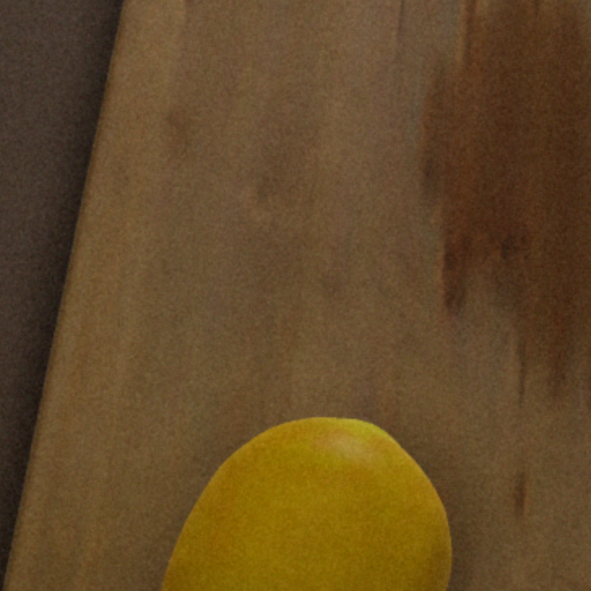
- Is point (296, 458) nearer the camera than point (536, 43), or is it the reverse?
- Point (296, 458)
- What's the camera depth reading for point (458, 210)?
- 21.6 inches
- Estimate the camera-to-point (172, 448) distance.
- 19.0 inches
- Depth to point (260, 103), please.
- 21.7 inches
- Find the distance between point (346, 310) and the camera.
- 20.5 inches
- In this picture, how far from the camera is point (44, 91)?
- 21.6 inches
